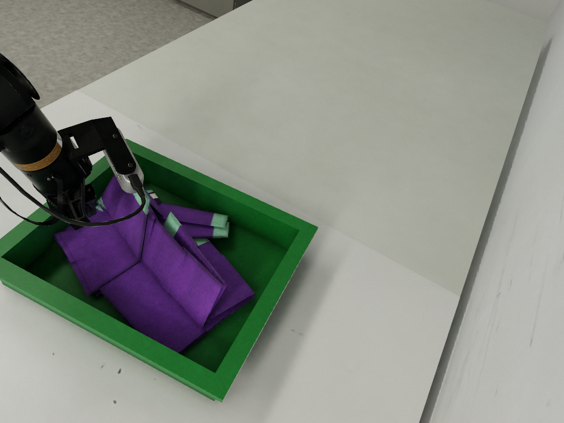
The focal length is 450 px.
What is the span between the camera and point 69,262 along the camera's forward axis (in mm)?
622

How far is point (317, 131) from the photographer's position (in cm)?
94.3

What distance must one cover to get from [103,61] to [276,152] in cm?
179.3

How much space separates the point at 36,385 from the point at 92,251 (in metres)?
0.184

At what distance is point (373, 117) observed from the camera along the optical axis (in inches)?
40.07

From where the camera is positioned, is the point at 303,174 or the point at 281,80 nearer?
the point at 303,174

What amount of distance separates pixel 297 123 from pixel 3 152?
59.6cm

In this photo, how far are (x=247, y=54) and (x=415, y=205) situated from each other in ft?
1.853

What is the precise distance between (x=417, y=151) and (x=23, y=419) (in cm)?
81.5

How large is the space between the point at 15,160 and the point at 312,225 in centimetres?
39.3

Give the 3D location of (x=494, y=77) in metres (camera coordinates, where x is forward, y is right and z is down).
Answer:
(1.264, 0.592, -0.373)

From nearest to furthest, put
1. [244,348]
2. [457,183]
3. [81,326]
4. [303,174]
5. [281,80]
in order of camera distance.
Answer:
[244,348]
[81,326]
[303,174]
[457,183]
[281,80]

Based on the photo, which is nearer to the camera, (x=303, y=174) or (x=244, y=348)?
(x=244, y=348)

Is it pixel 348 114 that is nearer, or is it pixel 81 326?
pixel 81 326

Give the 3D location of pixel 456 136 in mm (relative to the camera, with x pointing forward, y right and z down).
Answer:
(1025, 395, -168)

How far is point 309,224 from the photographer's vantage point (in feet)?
2.245

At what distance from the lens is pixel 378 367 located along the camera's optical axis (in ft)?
1.996

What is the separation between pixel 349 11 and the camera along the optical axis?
1.392 metres

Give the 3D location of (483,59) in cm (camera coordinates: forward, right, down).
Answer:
(133.2, 59.2, -44.6)

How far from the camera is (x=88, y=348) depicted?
1.827 feet

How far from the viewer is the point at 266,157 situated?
0.859m

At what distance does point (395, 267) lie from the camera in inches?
28.80

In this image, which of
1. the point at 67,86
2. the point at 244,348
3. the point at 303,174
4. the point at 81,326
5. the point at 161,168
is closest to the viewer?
the point at 244,348
